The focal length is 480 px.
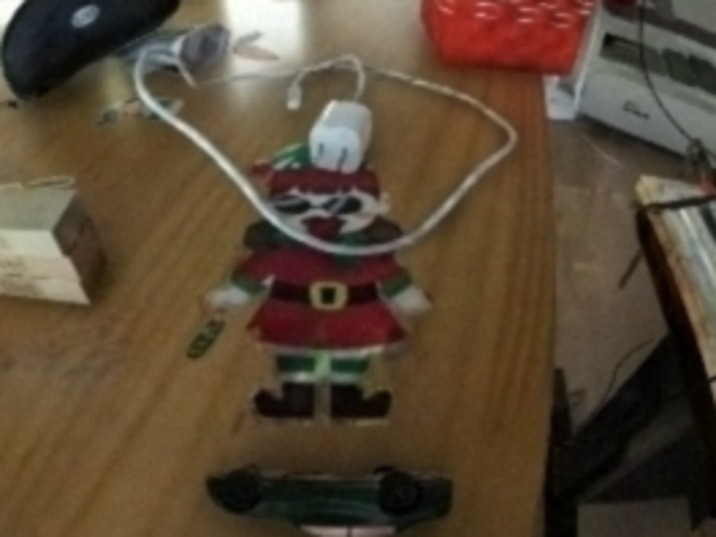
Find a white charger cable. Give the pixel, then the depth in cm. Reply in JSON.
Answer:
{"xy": [294, 101], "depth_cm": 27.7}

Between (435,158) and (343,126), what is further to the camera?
(435,158)

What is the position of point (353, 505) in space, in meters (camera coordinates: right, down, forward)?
(0.000, 0.062, 0.116)

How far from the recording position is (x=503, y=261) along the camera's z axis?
21.3cm

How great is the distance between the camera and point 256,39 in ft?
1.240

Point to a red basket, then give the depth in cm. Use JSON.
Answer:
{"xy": [494, 31], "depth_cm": 32.1}

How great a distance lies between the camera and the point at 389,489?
118 mm

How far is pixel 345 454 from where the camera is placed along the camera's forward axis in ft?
0.497

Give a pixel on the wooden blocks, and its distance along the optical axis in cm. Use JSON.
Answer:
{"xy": [58, 269], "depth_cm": 16.9}

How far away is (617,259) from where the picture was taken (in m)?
1.539

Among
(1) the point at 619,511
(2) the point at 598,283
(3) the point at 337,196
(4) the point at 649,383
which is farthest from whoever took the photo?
(2) the point at 598,283

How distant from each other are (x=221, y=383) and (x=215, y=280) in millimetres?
50

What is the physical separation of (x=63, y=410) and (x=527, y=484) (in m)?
0.167

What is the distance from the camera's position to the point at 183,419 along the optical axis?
155 mm

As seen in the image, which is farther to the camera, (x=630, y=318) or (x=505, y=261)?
(x=630, y=318)

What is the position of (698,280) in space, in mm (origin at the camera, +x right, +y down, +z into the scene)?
(467, 25, 548)

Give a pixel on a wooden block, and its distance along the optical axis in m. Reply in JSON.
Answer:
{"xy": [20, 215], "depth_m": 0.156}

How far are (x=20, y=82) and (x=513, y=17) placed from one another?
372 millimetres

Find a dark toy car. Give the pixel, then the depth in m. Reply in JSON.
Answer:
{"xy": [356, 511], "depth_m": 0.116}

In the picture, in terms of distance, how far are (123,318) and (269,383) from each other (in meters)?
0.069

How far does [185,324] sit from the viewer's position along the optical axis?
7.17 inches

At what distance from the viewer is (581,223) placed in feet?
5.425
